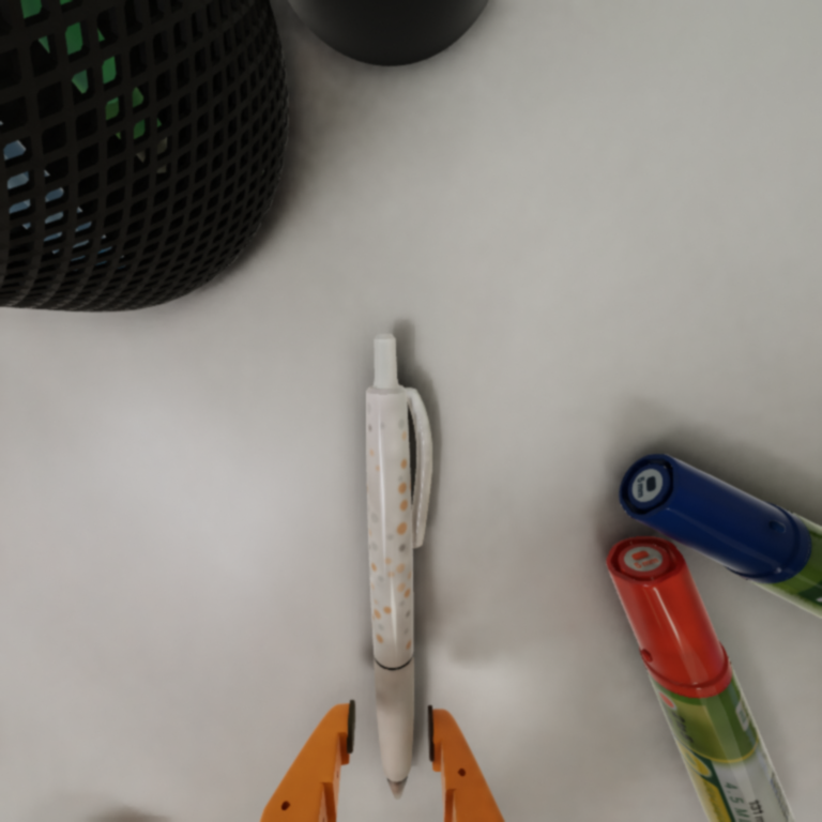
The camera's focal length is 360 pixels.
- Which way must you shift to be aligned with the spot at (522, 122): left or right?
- The spot at (522, 122) is positioned to the gripper's right.
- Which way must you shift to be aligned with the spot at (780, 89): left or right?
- The spot at (780, 89) is positioned to the gripper's right.
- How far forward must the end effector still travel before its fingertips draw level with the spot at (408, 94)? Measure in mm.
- In the gripper's forward direction, the gap from the tips to the spot at (408, 94) measures 21 mm.
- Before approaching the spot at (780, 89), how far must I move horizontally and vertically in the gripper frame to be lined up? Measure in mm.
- To center the spot at (780, 89) on the tool axis, the gripper moves 87 mm right and 150 mm up.
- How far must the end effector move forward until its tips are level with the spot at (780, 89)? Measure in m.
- Depth-wise, along the approach, the spot at (780, 89) lies in front of the fingers by 0.022 m.
